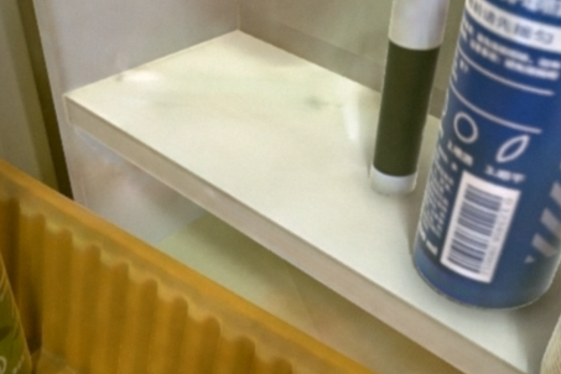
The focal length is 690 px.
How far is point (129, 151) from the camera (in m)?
0.26
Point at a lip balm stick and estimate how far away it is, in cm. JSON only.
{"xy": [404, 97], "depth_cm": 20.8}
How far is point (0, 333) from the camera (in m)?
0.25
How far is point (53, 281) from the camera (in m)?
0.27
